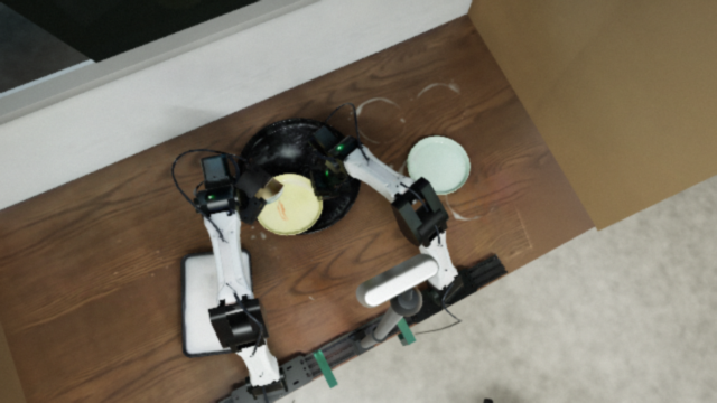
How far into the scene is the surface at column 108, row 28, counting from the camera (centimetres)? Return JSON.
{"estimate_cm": 108}

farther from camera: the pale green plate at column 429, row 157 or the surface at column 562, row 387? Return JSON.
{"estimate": "surface at column 562, row 387"}

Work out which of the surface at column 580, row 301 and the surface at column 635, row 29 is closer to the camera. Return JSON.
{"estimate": "surface at column 635, row 29"}

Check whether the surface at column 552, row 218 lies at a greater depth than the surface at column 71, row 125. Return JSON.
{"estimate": true}

